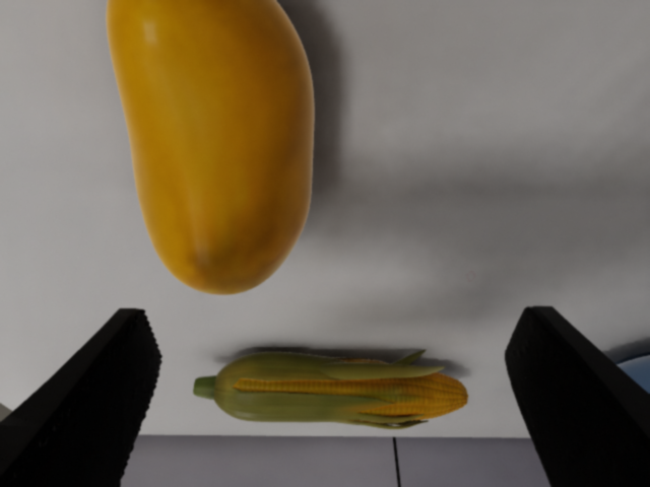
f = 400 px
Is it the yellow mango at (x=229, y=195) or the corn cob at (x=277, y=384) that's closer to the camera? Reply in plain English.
The yellow mango, I think.

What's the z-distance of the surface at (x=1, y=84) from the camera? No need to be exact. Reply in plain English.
Close to 15 cm.

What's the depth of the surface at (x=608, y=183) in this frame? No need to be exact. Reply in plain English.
Looks like 18 cm.

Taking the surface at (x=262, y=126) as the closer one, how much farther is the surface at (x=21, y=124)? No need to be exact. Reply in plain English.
By about 6 cm.

